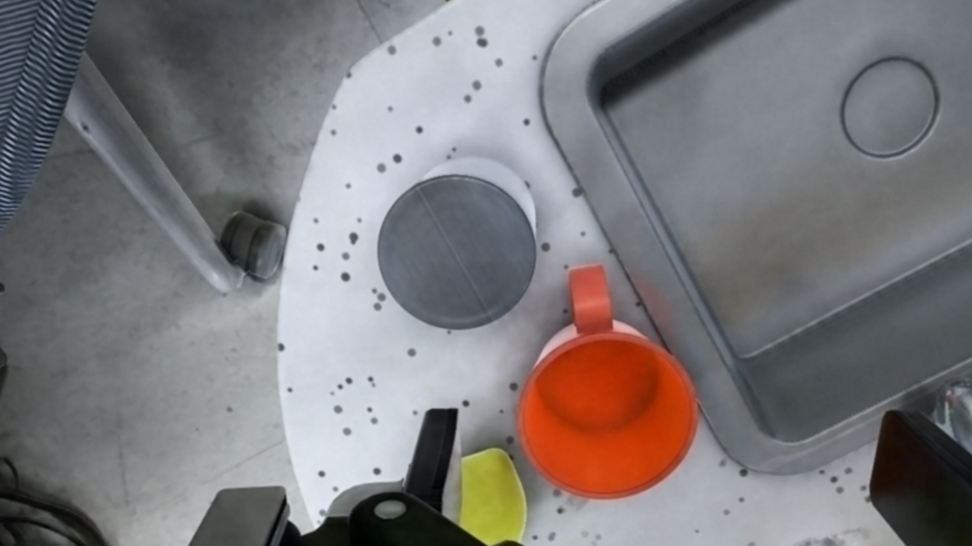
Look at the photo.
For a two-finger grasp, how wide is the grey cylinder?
~4.3 cm
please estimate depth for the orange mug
~28.3 cm
